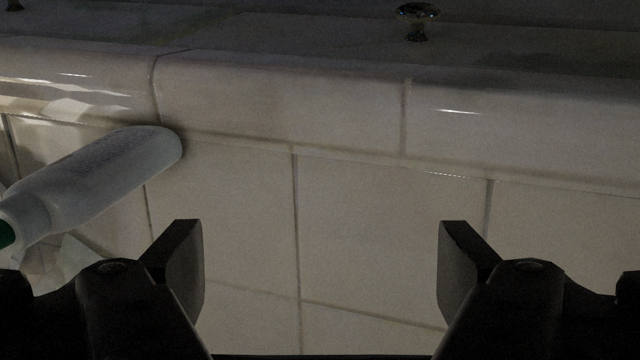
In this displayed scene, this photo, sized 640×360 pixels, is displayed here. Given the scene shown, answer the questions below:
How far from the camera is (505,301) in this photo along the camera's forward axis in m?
0.079

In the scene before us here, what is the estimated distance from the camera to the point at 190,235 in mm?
133

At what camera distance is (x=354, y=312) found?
39.1 centimetres

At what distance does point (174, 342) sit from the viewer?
68 millimetres

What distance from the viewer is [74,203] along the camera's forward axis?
11.96 inches

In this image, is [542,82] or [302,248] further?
[302,248]

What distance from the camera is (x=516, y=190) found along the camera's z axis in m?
0.317

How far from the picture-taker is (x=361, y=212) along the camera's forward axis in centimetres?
35.7

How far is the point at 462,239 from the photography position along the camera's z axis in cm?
13.0

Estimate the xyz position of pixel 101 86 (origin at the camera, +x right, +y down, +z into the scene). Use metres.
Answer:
(-0.138, -0.059, 0.385)

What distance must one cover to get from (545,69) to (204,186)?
220 millimetres

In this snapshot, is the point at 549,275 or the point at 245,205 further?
the point at 245,205

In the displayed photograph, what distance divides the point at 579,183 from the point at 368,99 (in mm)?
113

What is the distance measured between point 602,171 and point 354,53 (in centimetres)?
17.6

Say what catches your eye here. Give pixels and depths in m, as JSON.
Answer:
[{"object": "white glue bottle", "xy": [10, 222], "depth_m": 0.290}]

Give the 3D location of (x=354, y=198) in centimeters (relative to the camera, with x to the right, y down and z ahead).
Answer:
(2.0, 1.0, 35.4)

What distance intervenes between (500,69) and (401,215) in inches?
4.20
